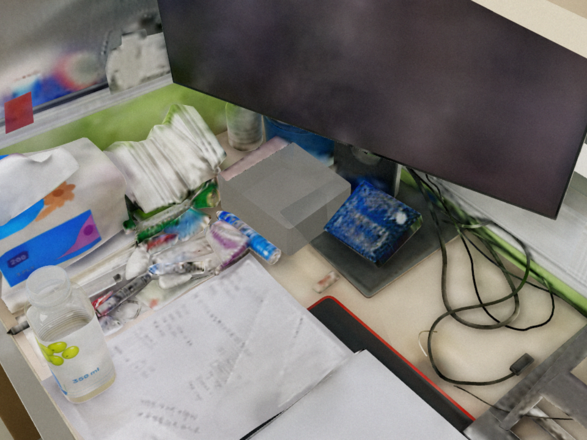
The distance of the white tissues @ (x=162, y=158) from the blue-and-white pen @ (x=153, y=269) is about 6.5 in.
The estimated depth of the blue-and-white pen @ (x=153, y=269) from the camera is 36.1 in.
The image puts the white tissues @ (x=162, y=158) at a depth of 38.7 in.
The distance between the lens and the grey metal laptop stand @ (x=566, y=357) is 30.2 in.
